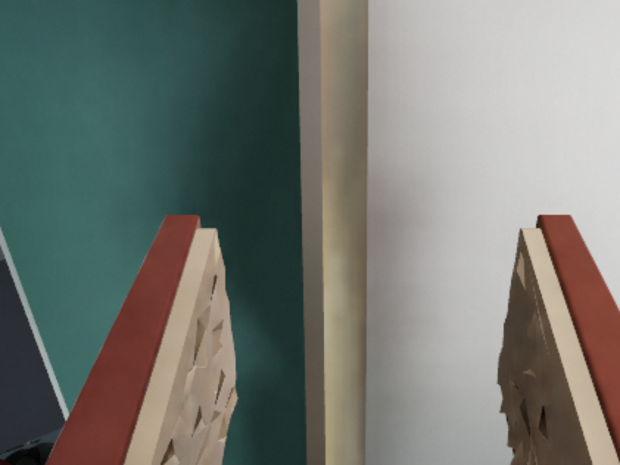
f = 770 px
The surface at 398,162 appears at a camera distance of 12.4 cm.
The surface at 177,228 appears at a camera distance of 8.0 cm.
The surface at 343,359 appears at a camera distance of 9.0 cm.
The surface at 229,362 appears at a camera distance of 8.6 cm.
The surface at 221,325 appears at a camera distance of 8.0 cm.
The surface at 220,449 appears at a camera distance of 8.1 cm.
